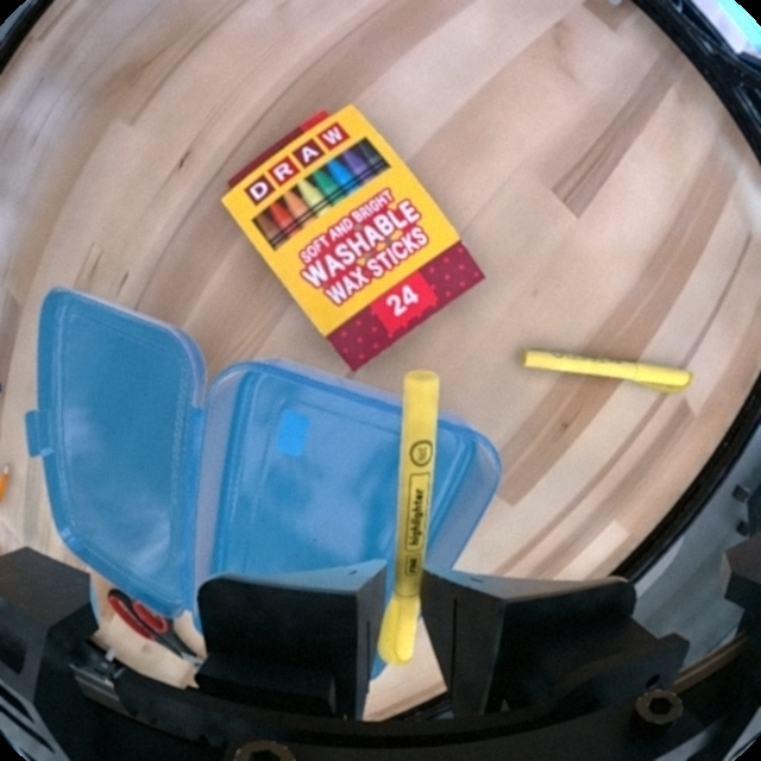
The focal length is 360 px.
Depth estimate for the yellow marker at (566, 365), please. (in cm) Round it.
Estimated at 17 cm.

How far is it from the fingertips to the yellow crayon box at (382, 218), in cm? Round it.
approx 14 cm

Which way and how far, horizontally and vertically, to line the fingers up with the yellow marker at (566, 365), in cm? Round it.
Move the gripper 9 cm right and 8 cm up.

